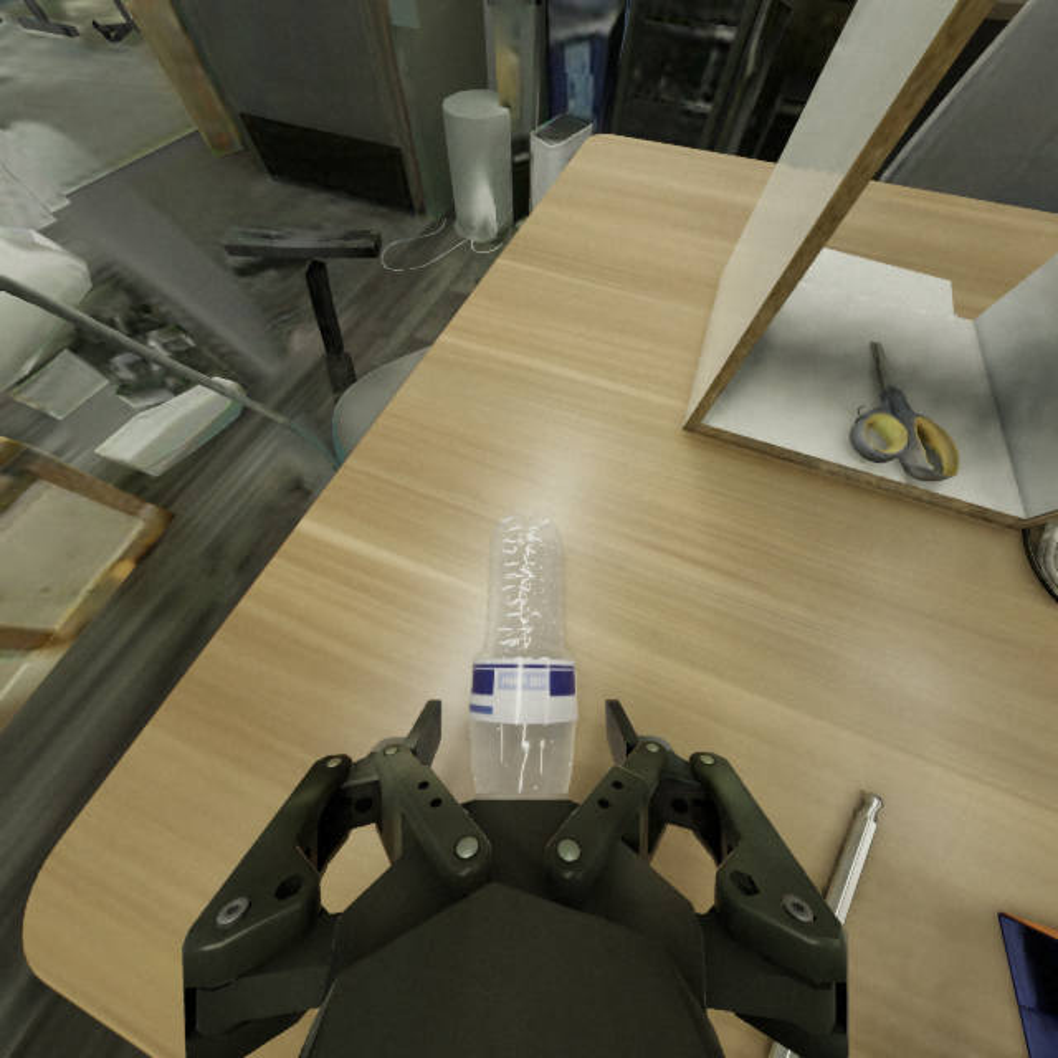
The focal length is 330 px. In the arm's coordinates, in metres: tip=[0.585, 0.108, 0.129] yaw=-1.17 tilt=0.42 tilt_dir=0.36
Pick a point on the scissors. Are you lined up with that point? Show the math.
Scissors: at (905, 442)
Going straight down, the gripper lands at: (523, 698)
Error right in the picture ≈ 0.348 m
Error up in the picture ≈ 0.211 m
Picture right, in the arm's axes = (cos(yaw), sin(yaw)) = (cos(-1.17), sin(-1.17)) = (0.390, -0.921)
Picture up, in the arm's axes = (-sin(yaw), cos(yaw)) = (0.921, 0.390)
Move = error right · picture right + error up · picture up = 0.348 · (0.390, -0.921) + 0.211 · (0.921, 0.390) = (0.330, -0.238) m
Target = tip + move = (0.585, 0.108) + (0.330, -0.238) = (0.915, -0.130) m
Distance to move = √(0.330² + (-0.238)²) = 0.407 m
Lined up (within 0.02 m)? 0.407 ≥ 0.02, so no
